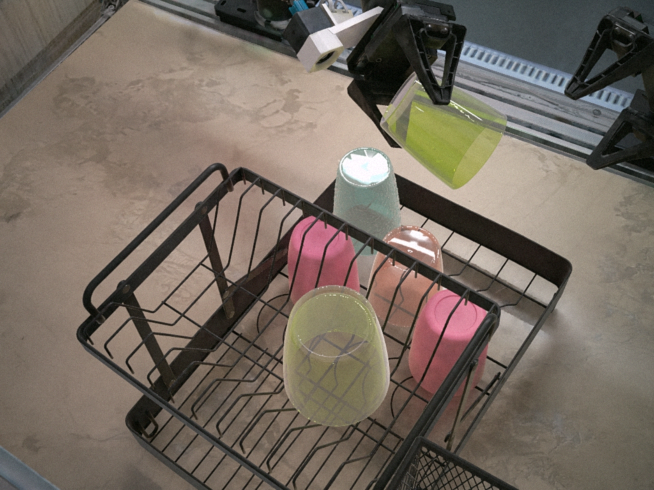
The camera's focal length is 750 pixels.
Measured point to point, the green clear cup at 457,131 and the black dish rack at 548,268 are 251 mm apart.
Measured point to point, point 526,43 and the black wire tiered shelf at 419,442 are 848 mm apart.
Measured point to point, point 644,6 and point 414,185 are 547 mm apart.
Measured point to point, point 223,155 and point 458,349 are 455 mm apart.
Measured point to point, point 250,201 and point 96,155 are 230 mm apart.
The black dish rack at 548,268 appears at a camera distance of 824 mm.
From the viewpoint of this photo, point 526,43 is 1096 mm away.
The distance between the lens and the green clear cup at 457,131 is 651 mm.
